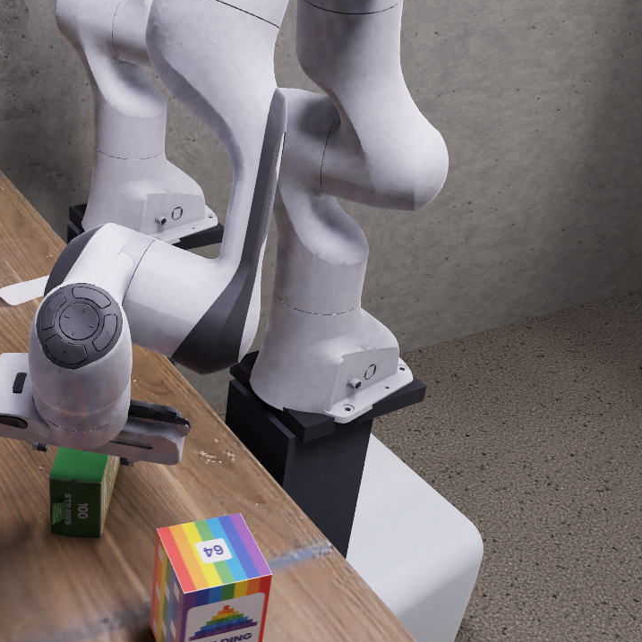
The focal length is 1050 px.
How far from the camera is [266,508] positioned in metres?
1.191

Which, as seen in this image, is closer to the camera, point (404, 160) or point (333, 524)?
point (404, 160)

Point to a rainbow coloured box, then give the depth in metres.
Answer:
[192,557], 0.934 metres

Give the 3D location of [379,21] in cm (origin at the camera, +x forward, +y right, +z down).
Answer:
(105.8, 5.9, -30.2)

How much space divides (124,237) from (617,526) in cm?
197.8

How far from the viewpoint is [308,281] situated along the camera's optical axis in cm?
124.6

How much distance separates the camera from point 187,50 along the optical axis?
856mm

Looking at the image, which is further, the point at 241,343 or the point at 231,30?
the point at 241,343

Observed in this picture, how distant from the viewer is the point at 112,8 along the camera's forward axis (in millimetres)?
1486

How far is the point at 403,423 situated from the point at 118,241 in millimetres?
1989

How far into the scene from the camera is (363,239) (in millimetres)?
1266

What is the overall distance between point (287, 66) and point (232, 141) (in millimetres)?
1549

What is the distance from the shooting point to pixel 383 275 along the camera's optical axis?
2.913 meters

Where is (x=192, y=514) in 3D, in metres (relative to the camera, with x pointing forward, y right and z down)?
(1.166, -0.143, 0.215)

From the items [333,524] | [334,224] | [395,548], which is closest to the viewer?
[334,224]

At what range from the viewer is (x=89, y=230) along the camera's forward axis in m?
0.927

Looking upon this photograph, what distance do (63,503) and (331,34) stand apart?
0.556 meters

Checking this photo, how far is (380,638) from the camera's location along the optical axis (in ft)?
3.445
